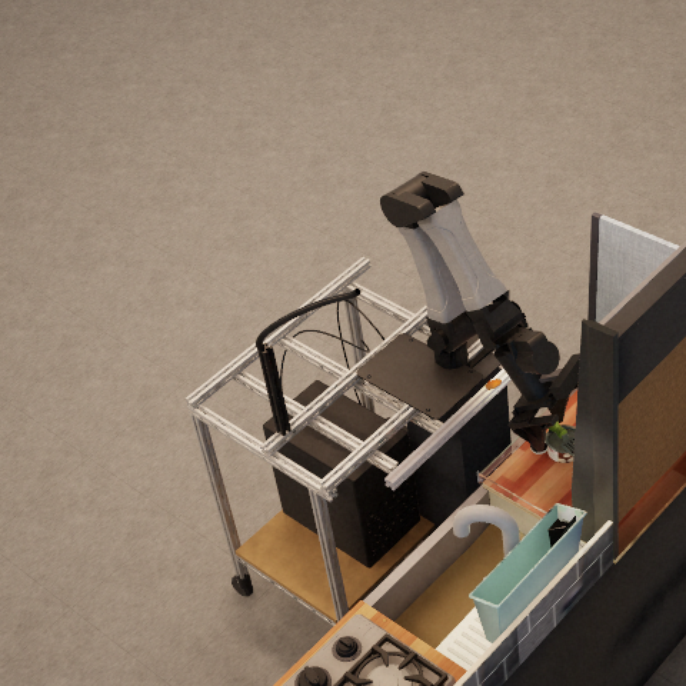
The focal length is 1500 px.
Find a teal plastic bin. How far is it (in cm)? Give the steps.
Pixel: (503, 610)
Endpoints: (480, 620), (582, 510)
Span in the image = sqrt((582 - 480)^2 + (620 - 510)^2) = 150 px
Real span: about 23.5 cm
Depth = focal length * real span / span in the image = 1500 * 23.5 / 150 = 235.0 cm
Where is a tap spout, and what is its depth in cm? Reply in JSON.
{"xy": [470, 518], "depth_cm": 230.8}
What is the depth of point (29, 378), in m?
3.70
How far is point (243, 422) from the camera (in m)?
3.54
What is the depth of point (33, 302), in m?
3.90
